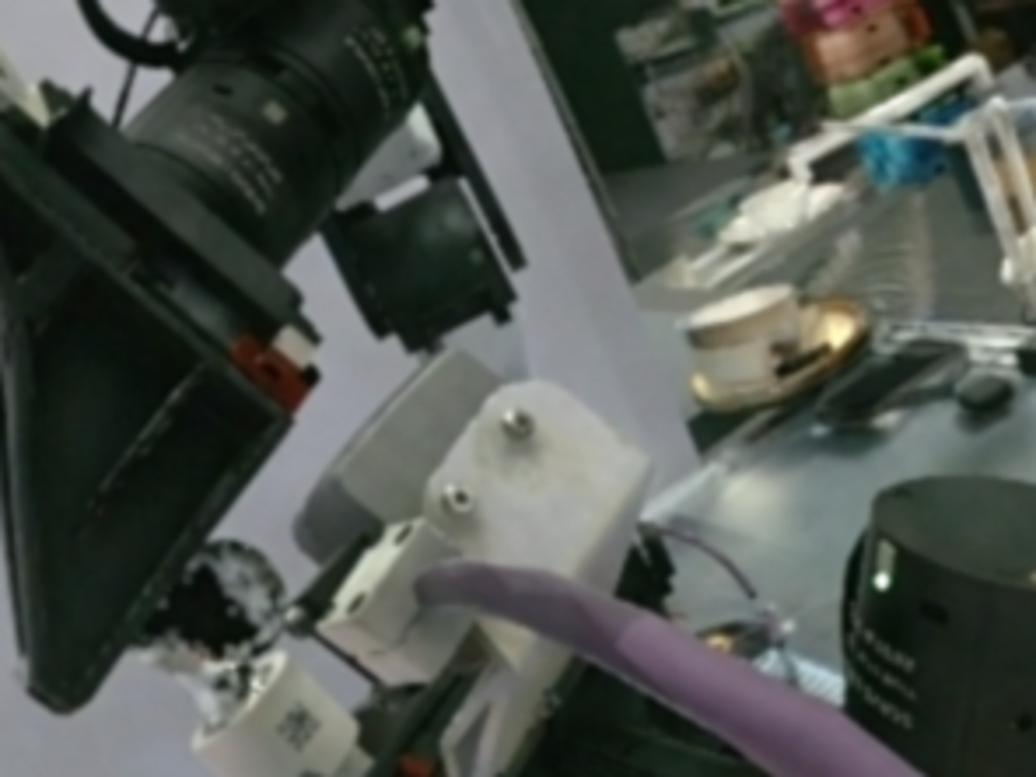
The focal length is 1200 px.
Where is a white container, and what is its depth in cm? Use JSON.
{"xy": [726, 348], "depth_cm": 121.1}
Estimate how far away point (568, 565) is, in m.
0.20
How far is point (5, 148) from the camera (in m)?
0.24
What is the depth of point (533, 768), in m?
0.22
